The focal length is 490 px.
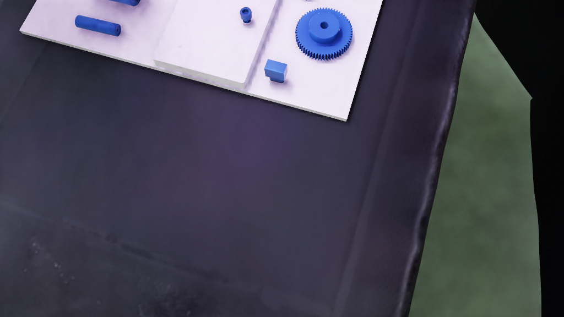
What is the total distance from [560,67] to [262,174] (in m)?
1.00

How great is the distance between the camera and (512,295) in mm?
1146

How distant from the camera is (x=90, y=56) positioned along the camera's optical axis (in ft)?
1.79

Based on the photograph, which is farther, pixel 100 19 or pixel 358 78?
pixel 100 19

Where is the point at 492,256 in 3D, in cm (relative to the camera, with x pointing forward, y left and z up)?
(117.8, -51.2, -23.7)

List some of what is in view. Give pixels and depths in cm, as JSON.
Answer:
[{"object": "large blue gear", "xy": [317, 41], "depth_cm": 51.9}, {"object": "blue block", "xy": [277, 74], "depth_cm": 49.6}, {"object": "blue rod", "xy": [114, 27], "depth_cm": 53.2}]

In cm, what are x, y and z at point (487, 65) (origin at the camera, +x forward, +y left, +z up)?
(135.9, -57.6, 26.2)

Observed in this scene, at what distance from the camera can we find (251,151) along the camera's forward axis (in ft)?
1.64

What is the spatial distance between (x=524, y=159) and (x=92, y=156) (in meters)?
1.12

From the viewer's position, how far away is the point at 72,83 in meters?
0.53

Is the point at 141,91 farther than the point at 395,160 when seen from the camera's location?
Yes

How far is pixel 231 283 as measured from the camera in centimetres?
45.3

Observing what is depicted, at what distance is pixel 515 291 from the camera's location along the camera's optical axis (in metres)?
1.15

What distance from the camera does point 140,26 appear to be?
1.798 ft

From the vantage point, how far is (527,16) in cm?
120.5

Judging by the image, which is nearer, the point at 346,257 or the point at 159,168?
the point at 346,257

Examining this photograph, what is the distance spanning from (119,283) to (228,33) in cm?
28.0

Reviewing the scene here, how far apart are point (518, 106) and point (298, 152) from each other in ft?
3.40
